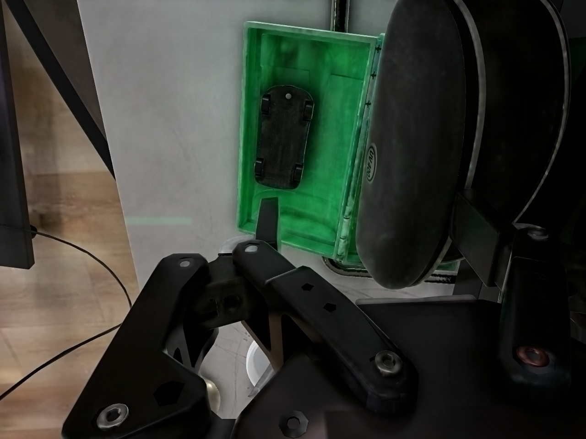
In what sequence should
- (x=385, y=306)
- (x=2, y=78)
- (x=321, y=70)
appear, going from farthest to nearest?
(x=2, y=78) → (x=321, y=70) → (x=385, y=306)

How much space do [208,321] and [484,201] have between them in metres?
0.10

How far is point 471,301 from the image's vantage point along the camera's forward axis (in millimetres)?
95

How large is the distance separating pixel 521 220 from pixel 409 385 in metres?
0.19

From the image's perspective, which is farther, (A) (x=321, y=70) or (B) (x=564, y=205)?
(A) (x=321, y=70)

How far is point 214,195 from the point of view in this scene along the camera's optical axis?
303 mm

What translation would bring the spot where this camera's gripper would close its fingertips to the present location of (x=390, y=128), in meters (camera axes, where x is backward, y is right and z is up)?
(0.001, 0.012, 0.034)

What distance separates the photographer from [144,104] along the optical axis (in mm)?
269

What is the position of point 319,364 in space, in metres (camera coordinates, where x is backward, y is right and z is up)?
(-0.079, 0.005, -0.029)

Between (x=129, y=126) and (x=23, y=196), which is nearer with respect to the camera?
(x=129, y=126)

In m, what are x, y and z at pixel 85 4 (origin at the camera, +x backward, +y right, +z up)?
(-0.239, -0.126, 0.131)

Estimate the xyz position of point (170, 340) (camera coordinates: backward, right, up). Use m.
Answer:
(-0.087, -0.027, -0.027)

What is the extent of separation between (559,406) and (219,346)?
0.34 metres

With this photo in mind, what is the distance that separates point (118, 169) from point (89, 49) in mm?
81

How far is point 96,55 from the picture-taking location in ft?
0.83

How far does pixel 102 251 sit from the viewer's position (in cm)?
103.1

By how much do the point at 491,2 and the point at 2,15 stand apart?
831 mm

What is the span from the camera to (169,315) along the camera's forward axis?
3.55 inches

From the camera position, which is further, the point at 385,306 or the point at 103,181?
the point at 103,181

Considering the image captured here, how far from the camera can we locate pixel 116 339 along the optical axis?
85mm

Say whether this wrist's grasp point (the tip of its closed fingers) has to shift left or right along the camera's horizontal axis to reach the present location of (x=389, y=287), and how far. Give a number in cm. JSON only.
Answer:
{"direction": "right", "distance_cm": 2.4}

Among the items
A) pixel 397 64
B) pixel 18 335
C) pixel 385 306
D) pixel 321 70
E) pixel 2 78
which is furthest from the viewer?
pixel 18 335

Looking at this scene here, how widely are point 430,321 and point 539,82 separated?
16.1 cm

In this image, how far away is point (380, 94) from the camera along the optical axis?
0.17 m

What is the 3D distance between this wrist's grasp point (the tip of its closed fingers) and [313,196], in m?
0.12

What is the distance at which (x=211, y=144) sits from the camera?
283 millimetres

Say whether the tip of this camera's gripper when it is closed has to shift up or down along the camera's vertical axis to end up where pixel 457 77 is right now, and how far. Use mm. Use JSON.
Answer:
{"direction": "up", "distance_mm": 45}
